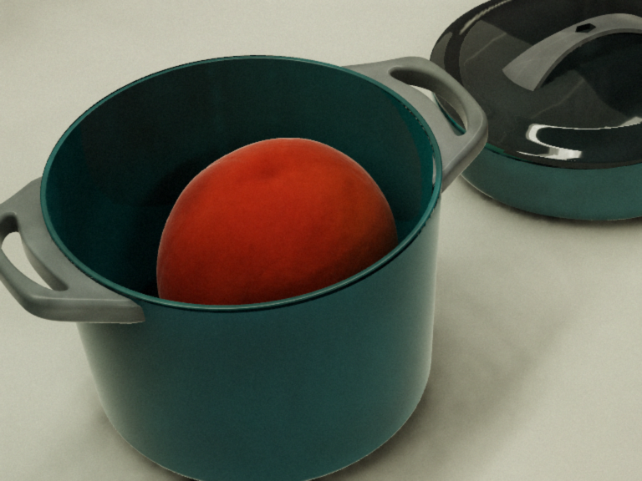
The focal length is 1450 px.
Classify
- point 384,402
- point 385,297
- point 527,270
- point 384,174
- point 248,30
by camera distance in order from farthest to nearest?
1. point 248,30
2. point 527,270
3. point 384,174
4. point 384,402
5. point 385,297

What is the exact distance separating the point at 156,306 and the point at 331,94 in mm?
111

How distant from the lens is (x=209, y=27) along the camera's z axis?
24.34 inches

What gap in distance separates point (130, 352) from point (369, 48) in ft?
0.796

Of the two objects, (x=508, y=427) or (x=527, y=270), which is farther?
(x=527, y=270)

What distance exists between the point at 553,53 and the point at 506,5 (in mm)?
48

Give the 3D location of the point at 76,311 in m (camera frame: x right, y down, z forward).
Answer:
(-0.063, 0.019, 0.376)

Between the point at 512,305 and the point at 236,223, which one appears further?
the point at 512,305

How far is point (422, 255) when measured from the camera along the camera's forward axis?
1.304 feet

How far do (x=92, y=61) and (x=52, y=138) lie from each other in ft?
0.173

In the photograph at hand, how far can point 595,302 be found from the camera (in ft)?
1.576

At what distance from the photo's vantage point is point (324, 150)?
42.6 cm

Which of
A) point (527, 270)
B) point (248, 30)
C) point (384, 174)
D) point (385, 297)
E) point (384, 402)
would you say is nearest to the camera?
point (385, 297)

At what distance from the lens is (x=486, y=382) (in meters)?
0.456

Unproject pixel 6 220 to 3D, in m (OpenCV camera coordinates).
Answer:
(-0.088, -0.005, 0.404)

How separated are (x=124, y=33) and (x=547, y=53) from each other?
0.642ft

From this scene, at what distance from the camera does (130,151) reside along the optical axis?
45.7cm

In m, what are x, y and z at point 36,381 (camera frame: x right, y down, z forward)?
(-0.092, 0.046, 0.468)

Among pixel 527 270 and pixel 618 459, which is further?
pixel 527 270

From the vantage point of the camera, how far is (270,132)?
47.0cm

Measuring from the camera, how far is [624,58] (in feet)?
1.708

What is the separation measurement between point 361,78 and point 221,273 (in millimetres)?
81

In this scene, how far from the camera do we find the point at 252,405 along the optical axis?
39.6cm
